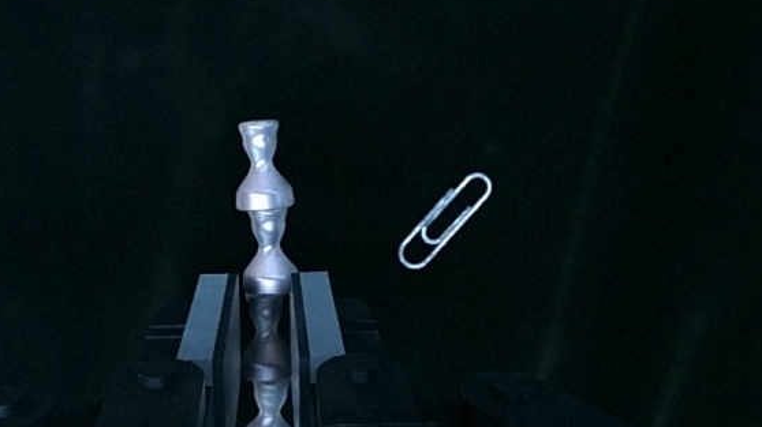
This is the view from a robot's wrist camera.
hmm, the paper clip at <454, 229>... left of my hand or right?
right
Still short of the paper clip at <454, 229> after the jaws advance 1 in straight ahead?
yes
